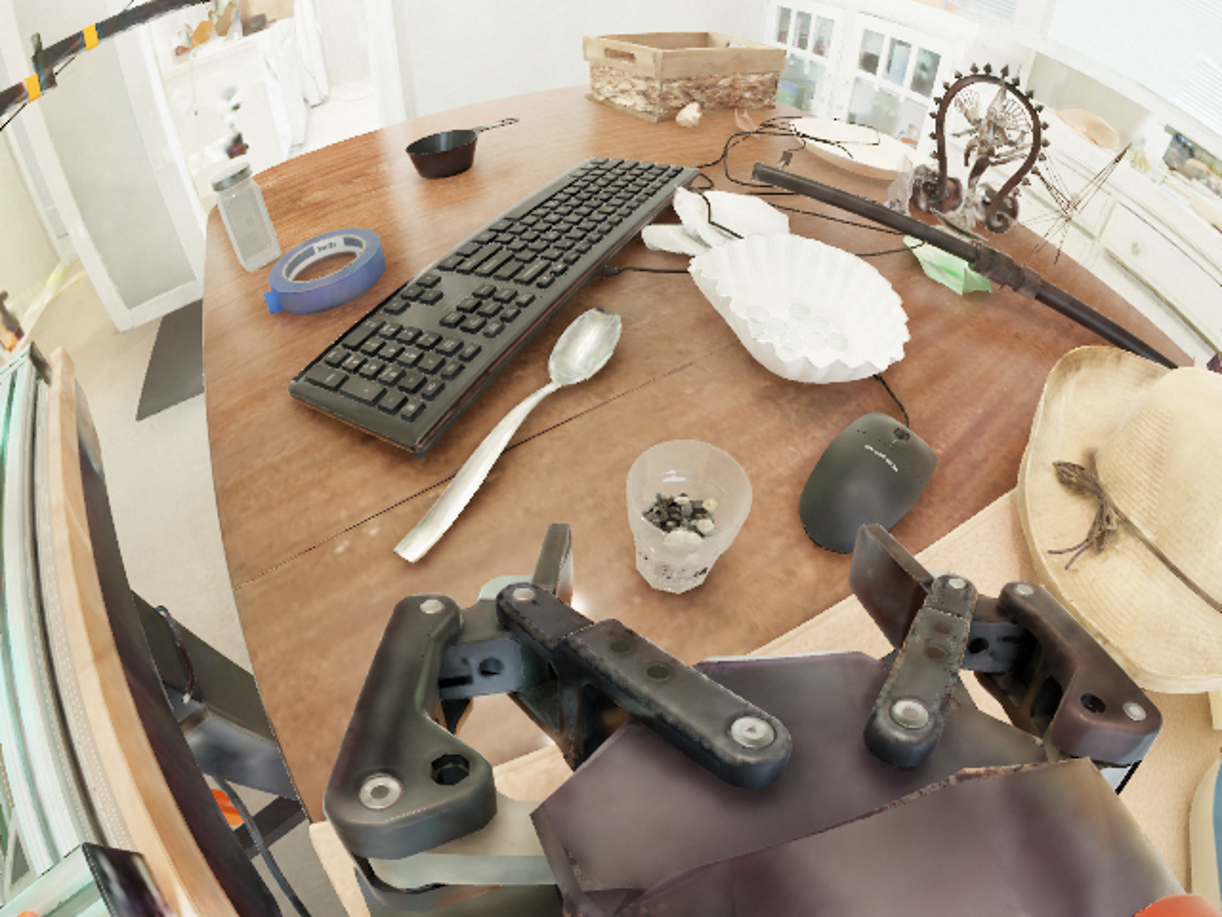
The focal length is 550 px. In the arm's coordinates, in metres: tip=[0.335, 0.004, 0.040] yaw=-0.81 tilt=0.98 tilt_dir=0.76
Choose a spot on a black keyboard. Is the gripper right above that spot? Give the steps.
Black keyboard: pixel (451, 308)
Spot straight below the gripper: (674, 643)
Offset right in the image ≈ -0.149 m
Offset up in the image ≈ 0.232 m
Image right, in the arm's axes = (cos(yaw), sin(yaw)) = (cos(-0.81), sin(-0.81)) = (0.689, -0.724)
Image up, in the arm's axes = (-sin(yaw), cos(yaw)) = (0.724, 0.689)
Move = offset right × image right + offset up × image up = -0.149 × (0.689, -0.724) + 0.232 × (0.724, 0.689) = (0.065, 0.268) m
Target = tip + move = (0.335, 0.004) + (0.065, 0.268) = (0.400, 0.272) m
Distance to move = √(0.065² + 0.268²) = 0.276 m
Lined up (within 0.02 m)? 0.276 ≥ 0.02, so no
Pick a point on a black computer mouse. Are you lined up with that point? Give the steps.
Black computer mouse: pixel (869, 459)
Spot straight below the gripper: (674, 643)
Offset right in the image ≈ 0.107 m
Offset up in the image ≈ 0.086 m
Image right, in the arm's axes = (cos(yaw), sin(yaw)) = (cos(-0.81), sin(-0.81)) = (0.689, -0.724)
Image up, in the arm's axes = (-sin(yaw), cos(yaw)) = (0.724, 0.689)
Move = offset right × image right + offset up × image up = 0.107 × (0.689, -0.724) + 0.086 × (0.724, 0.689) = (0.136, -0.018) m
Target = tip + move = (0.335, 0.004) + (0.136, -0.018) = (0.471, -0.014) m
Distance to move = √(0.136² + (-0.018)²) = 0.137 m
Lined up (within 0.02 m)? 0.137 ≥ 0.02, so no
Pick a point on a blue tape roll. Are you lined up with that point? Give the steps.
Blue tape roll: pixel (298, 304)
Spot straight below the gripper: (674, 643)
Offset right in the image ≈ -0.295 m
Offset up in the image ≈ 0.257 m
Image right, in the arm's axes = (cos(yaw), sin(yaw)) = (cos(-0.81), sin(-0.81)) = (0.689, -0.724)
Image up, in the arm's axes = (-sin(yaw), cos(yaw)) = (0.724, 0.689)
Move = offset right × image right + offset up × image up = -0.295 × (0.689, -0.724) + 0.257 × (0.724, 0.689) = (-0.017, 0.391) m
Target = tip + move = (0.335, 0.004) + (-0.017, 0.391) = (0.318, 0.395) m
Distance to move = √((-0.017)² + 0.391²) = 0.391 m
Lined up (within 0.02 m)? 0.391 ≥ 0.02, so no
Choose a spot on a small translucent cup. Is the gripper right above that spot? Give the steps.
Small translucent cup: pixel (688, 461)
Spot straight below the gripper: (674, 643)
Offset right in the image ≈ 0.003 m
Offset up in the image ≈ 0.068 m
Image right, in the arm's axes = (cos(yaw), sin(yaw)) = (cos(-0.81), sin(-0.81)) = (0.689, -0.724)
Image up, in the arm's axes = (-sin(yaw), cos(yaw)) = (0.724, 0.689)
Move = offset right × image right + offset up × image up = 0.003 × (0.689, -0.724) + 0.068 × (0.724, 0.689) = (0.051, 0.045) m
Target = tip + move = (0.335, 0.004) + (0.051, 0.045) = (0.386, 0.049) m
Distance to move = √(0.051² + 0.045²) = 0.068 m
Lined up (within 0.02 m)? 0.068 ≥ 0.02, so no
